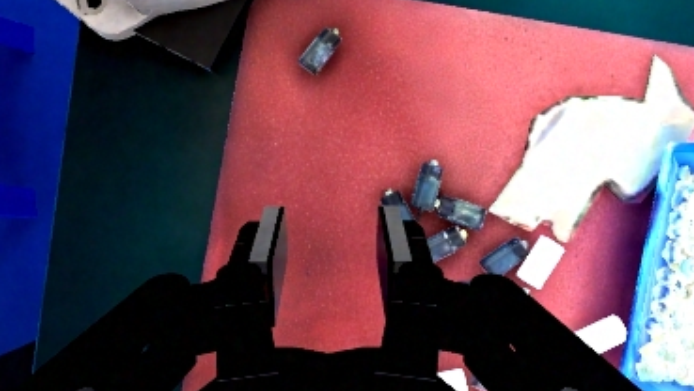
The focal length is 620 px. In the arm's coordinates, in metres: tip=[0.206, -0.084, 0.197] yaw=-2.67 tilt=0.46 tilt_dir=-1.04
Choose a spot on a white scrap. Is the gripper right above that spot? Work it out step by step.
White scrap: at (668, 123)
Going straight down, the gripper lands at: (340, 225)
Offset right in the image ≈ 0.171 m
Offset up in the image ≈ 0.054 m
Image right, in the arm's axes = (cos(yaw), sin(yaw)) = (cos(-2.67), sin(-2.67)) = (-0.891, -0.454)
Image up, in the arm's axes = (-sin(yaw), cos(yaw)) = (0.454, -0.891)
Move = offset right * image right + offset up * image up = 0.171 * (-0.891, -0.454) + 0.054 * (0.454, -0.891) = (-0.128, -0.126) m
Goal = tip + move = (0.206, -0.084) + (-0.128, -0.126) = (0.078, -0.210) m
Distance to move = sqrt((-0.128)^2 + (-0.126)^2) = 0.180 m
Lined up (within 0.02 m)? 0.180 >= 0.02, so no
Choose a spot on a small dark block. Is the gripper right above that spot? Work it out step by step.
Small dark block: at (497, 265)
Going straight down, the gripper lands at: (340, 225)
Offset right in the image ≈ 0.080 m
Offset up in the image ≈ -0.019 m
Image right, in the arm's axes = (cos(yaw), sin(yaw)) = (cos(-2.67), sin(-2.67)) = (-0.891, -0.454)
Image up, in the arm's axes = (-sin(yaw), cos(yaw)) = (0.454, -0.891)
Move = offset right * image right + offset up * image up = 0.080 * (-0.891, -0.454) + (-0.019) * (0.454, -0.891) = (-0.080, -0.019) m
Goal = tip + move = (0.206, -0.084) + (-0.080, -0.019) = (0.126, -0.103) m
Distance to move = sqrt((-0.080)^2 + (-0.019)^2) = 0.082 m
Lined up (within 0.02 m)? 0.082 >= 0.02, so no
